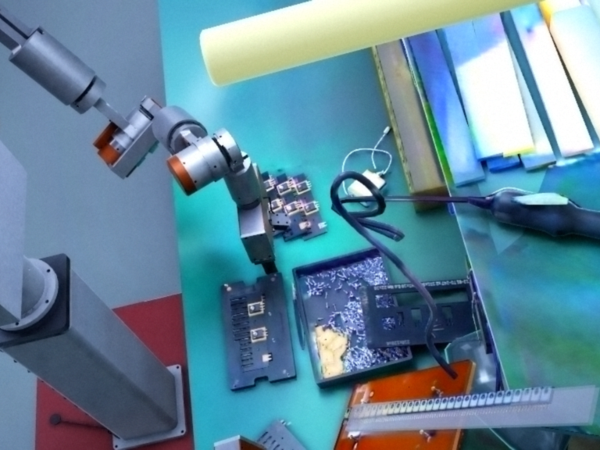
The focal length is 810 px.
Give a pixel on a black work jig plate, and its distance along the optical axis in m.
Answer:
(275, 326), 1.484 m

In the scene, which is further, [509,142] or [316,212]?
[316,212]

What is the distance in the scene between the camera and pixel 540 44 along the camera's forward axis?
1.31m

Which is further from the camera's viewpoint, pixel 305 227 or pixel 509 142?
pixel 305 227

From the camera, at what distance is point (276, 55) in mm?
376

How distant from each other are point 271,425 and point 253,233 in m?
0.33

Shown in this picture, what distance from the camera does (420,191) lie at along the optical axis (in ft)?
4.90

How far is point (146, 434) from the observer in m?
1.88

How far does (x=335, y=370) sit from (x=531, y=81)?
0.59 m

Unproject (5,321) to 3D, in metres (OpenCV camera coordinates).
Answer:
(-0.437, 0.143, 1.205)

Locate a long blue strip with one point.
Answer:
[426, 52]

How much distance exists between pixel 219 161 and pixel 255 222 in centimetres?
15.8

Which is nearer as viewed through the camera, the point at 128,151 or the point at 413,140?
the point at 128,151

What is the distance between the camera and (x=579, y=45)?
1264 mm

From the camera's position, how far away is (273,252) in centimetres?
139.2

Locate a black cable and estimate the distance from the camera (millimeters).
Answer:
(397, 233), 1051 millimeters

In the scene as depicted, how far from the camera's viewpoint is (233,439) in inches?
45.60

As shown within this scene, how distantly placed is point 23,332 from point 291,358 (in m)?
0.47

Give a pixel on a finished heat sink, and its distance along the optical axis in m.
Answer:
(294, 210), 1.607 m

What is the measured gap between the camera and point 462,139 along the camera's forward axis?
1246 mm

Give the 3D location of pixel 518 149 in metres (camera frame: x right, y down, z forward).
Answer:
(0.325, -0.112, 1.203)

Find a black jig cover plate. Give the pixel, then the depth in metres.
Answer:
[387, 340], 1.387 metres
